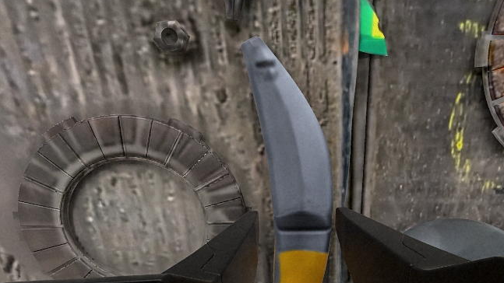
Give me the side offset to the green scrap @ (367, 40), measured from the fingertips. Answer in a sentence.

That's 28mm to the right.

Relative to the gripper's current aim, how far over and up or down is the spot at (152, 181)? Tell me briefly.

63mm to the left and 17mm up, roughly.

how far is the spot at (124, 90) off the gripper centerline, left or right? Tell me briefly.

Estimate: 69mm to the left.

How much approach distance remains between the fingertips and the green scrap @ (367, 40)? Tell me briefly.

7mm from the fingertips.

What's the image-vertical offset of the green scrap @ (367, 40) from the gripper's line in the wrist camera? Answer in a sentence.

Shift 75mm up to line up.

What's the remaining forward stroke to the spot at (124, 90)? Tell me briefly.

Something like 5mm.

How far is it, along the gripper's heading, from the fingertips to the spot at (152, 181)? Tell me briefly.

6mm in the pointing direction.

